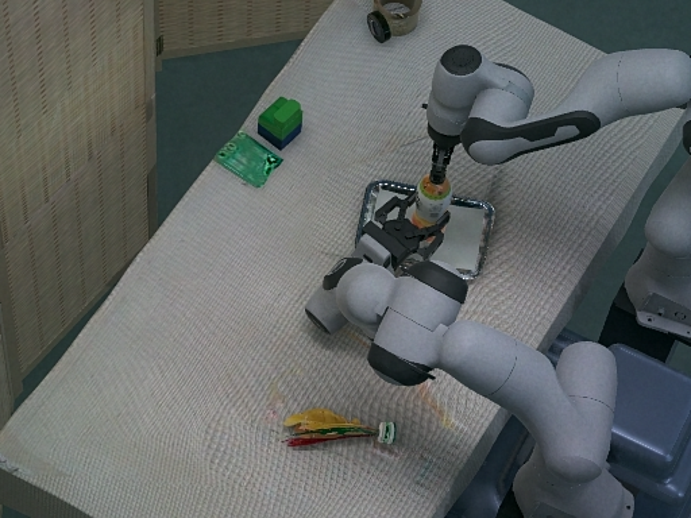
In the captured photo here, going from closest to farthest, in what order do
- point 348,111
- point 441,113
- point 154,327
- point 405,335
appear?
point 405,335, point 441,113, point 154,327, point 348,111

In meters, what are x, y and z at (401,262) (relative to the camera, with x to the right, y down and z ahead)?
(0.107, 0.006, 3.977)

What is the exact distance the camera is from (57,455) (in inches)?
150.46

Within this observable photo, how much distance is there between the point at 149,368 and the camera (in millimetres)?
3923

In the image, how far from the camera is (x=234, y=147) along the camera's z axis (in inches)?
164.52

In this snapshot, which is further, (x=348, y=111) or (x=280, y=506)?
(x=348, y=111)

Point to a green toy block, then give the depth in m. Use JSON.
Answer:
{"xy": [278, 112], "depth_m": 4.121}

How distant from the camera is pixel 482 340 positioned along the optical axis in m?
3.404

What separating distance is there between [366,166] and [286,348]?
44.5cm

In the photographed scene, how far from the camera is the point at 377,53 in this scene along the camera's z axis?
14.196 feet

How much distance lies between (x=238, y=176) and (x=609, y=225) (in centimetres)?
74.4

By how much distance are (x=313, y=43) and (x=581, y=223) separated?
26.59 inches

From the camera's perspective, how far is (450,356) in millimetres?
3404

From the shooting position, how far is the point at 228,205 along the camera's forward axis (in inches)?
162.05

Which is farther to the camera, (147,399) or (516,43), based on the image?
(516,43)

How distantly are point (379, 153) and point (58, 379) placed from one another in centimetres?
80.6

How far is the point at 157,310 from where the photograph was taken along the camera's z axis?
3.987 meters

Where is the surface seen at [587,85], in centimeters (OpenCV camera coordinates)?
(40.7, -29.1, 351.1)

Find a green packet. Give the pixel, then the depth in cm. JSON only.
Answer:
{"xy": [244, 151], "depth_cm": 417.5}

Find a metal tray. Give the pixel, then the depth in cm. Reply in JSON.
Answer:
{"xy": [483, 204], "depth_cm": 414.0}
